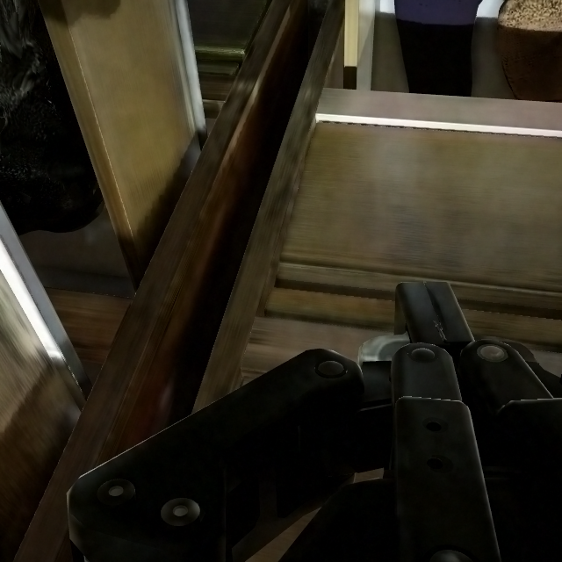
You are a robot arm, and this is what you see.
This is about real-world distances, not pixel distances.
dist pixel [11, 205] to pixel [496, 192] - 38 centimeters
range pixel [356, 452] to pixel [415, 496] - 4 centimeters
camera depth of pixel [415, 496] - 8 centimeters
pixel [356, 452]/pixel [369, 551] closer to camera - Pixel [369, 551]
est. distance pixel [369, 551] to pixel [313, 345] - 29 centimeters
pixel [11, 205] depth - 52 centimeters
farther target (pixel [313, 345], pixel [496, 192]) - Pixel [496, 192]
depth at pixel [180, 79] - 47 centimeters
